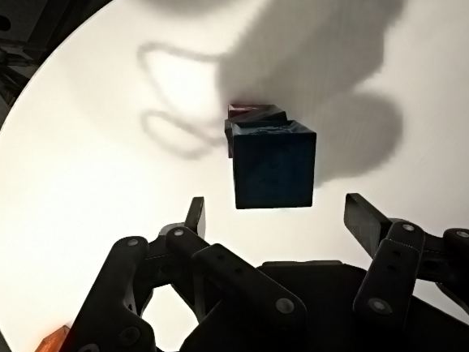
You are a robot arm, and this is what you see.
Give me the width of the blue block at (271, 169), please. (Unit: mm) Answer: 55 mm
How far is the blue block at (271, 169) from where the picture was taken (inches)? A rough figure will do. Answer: 7 in
